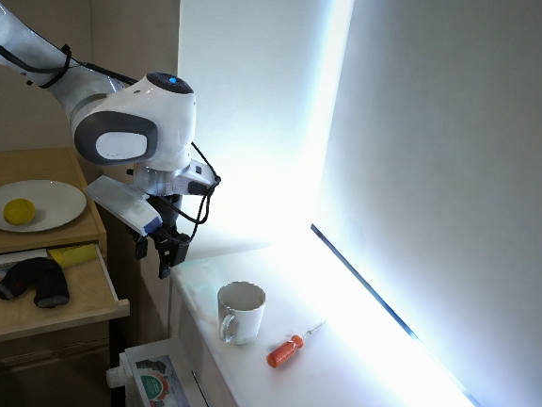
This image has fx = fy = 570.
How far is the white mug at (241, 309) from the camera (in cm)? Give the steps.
Physical span ≈ 12.7 cm
Edges: (241, 281), (241, 345)
Apparent span = 345 - 281 = 64 px
Depth = focal length · physical span / apparent span = 570 · 12.7 / 64 = 113.1 cm
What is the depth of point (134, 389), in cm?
127.7
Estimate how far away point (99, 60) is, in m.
1.856
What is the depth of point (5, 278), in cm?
130.9
